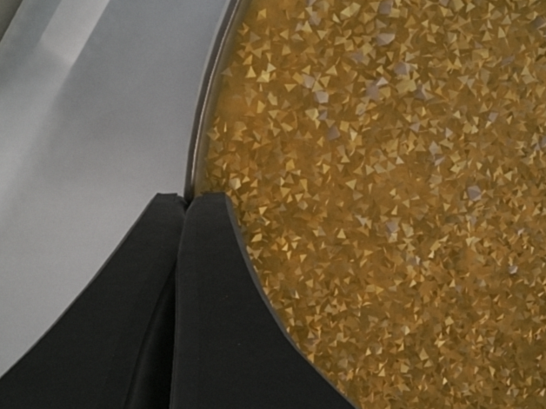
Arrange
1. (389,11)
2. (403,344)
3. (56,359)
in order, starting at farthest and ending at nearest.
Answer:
(403,344), (389,11), (56,359)

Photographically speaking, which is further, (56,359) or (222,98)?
(222,98)

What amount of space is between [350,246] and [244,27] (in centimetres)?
3.6

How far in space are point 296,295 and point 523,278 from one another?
1.71 inches

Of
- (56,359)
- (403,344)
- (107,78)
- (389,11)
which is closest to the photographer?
(56,359)

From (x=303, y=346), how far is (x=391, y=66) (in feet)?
0.144

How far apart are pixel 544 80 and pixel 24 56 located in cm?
11.9

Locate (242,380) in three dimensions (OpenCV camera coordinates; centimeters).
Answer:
(-0.3, 1.5, 6.6)

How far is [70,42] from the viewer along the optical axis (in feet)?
0.616

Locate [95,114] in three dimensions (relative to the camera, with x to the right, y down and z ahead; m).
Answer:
(-0.046, -0.023, 0.198)

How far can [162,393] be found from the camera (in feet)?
0.275

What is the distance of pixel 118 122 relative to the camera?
200 mm

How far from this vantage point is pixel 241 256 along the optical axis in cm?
8.5

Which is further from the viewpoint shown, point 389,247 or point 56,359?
point 389,247

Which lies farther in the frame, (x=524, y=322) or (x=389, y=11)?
(x=524, y=322)

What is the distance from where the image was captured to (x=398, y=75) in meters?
0.103

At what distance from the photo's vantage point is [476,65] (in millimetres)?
111

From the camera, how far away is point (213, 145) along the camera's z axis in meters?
0.102

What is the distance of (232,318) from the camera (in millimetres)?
75

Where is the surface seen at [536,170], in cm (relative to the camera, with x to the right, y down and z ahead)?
(4.3, -0.5, 12.6)

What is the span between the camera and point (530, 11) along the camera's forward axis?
0.109 metres

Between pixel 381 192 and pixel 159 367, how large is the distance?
0.045 m
